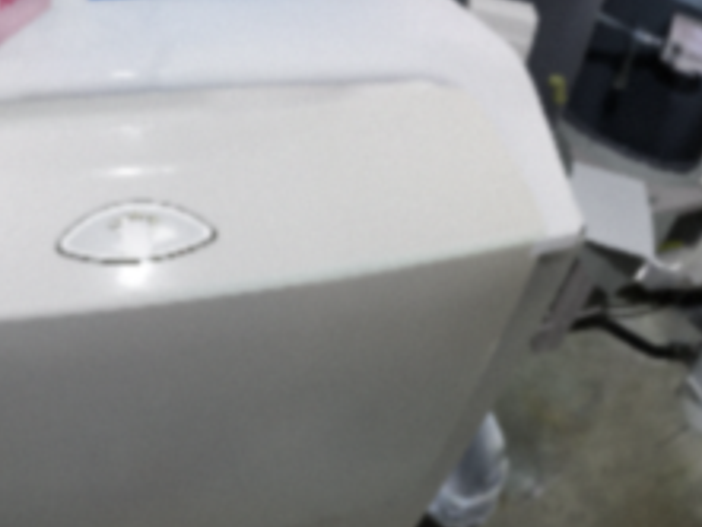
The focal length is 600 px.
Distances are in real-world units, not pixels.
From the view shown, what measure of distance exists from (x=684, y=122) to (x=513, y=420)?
0.804m

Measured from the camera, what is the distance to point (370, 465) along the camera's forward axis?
602 mm

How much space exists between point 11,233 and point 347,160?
0.715 ft

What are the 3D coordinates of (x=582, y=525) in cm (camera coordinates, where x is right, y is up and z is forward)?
(47.6, -56.6, 113.4)

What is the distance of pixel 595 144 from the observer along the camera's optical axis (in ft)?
4.356

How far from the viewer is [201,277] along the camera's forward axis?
343 millimetres

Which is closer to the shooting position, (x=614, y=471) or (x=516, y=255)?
(x=516, y=255)

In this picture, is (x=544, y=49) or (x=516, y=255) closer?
(x=516, y=255)

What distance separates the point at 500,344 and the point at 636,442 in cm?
101.5

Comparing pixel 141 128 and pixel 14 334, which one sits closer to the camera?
pixel 14 334

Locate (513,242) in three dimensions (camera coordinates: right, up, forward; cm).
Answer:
(11.5, 1.3, 41.9)

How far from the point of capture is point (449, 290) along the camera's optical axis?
428mm

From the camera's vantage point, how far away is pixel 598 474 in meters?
1.229

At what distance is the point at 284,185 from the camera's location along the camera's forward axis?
14.74 inches

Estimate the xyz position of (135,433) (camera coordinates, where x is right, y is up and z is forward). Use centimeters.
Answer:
(-15.8, -13.0, 41.9)

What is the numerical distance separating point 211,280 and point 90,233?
76 mm

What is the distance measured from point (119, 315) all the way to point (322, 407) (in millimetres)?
204

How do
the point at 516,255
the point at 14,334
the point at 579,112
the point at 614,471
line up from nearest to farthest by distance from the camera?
the point at 14,334 < the point at 516,255 < the point at 614,471 < the point at 579,112

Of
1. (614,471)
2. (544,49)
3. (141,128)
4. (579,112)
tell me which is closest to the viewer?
(141,128)

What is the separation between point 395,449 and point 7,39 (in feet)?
1.659

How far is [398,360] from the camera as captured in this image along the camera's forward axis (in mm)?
470

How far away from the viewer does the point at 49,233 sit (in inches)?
12.59

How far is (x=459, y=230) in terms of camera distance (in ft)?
1.331
